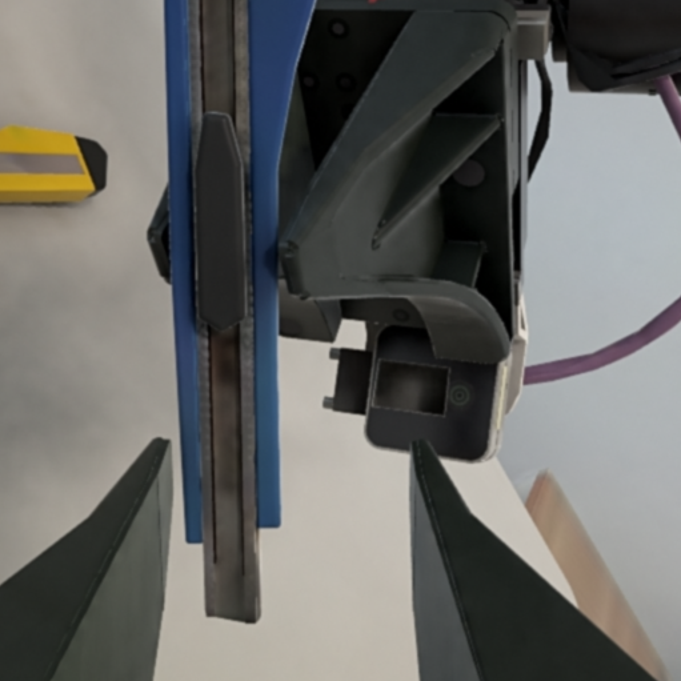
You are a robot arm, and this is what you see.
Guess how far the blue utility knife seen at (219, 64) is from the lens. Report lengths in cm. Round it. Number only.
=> 16
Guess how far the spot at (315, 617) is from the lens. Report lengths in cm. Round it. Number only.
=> 47
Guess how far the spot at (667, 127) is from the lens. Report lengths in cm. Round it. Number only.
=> 123
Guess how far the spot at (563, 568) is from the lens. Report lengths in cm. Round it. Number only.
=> 134
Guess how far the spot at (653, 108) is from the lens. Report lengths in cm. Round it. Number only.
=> 123
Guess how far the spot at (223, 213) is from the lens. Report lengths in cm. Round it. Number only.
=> 16
